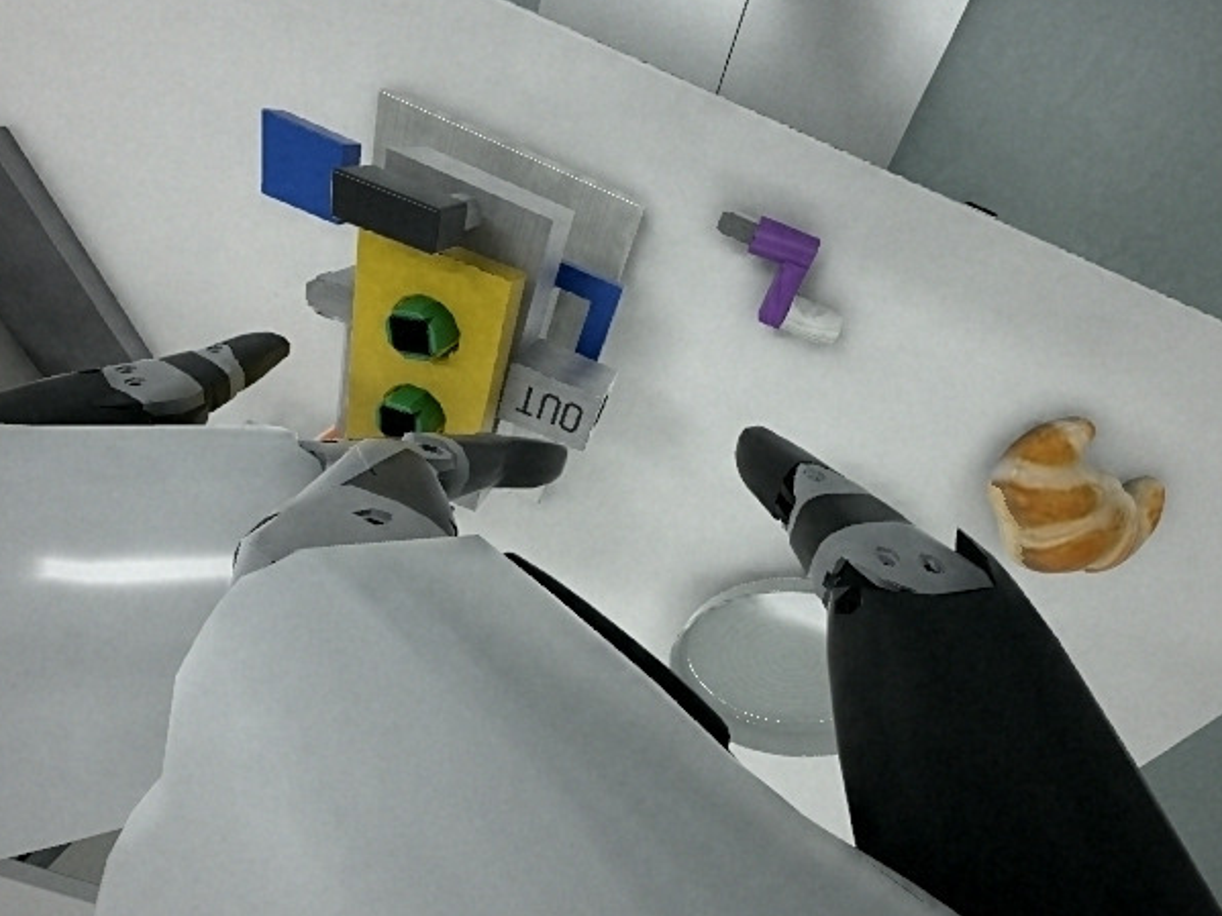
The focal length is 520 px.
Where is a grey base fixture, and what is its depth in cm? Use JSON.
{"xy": [584, 251], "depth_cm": 27.7}
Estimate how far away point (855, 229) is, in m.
0.268
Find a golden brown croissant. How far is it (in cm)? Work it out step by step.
Position in the image: (1108, 515)
Opposite edges: (1005, 450), (1128, 558)
Size in pixels = √((1128 − 1005)² + (558 − 450)²) = 164 px
Physical size ≈ 9.3 cm
Depth = focal length × physical size ÷ size in pixels = 520 × 9.3 ÷ 164 = 29.5 cm
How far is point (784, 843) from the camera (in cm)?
3.3
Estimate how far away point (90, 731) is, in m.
0.093
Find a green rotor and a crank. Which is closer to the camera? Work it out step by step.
Green rotor: pixel (413, 329), depth ≈ 20.4 cm
Crank: pixel (812, 317), depth ≈ 27.3 cm
Compare the depths: 20.4 < 27.3
Closer to the camera: green rotor
